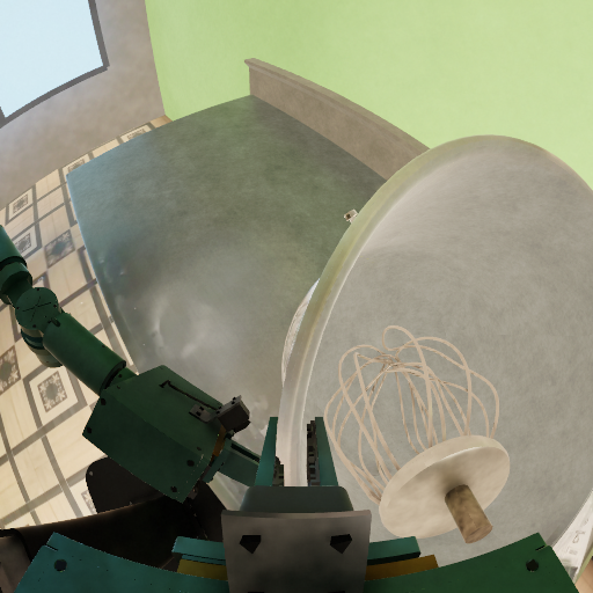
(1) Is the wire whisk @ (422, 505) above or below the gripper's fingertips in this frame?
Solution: below
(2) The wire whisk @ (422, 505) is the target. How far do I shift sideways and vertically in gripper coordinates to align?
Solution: right: 4.1 in and down: 4.4 in
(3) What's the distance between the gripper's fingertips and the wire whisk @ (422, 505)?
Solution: 6.0 in
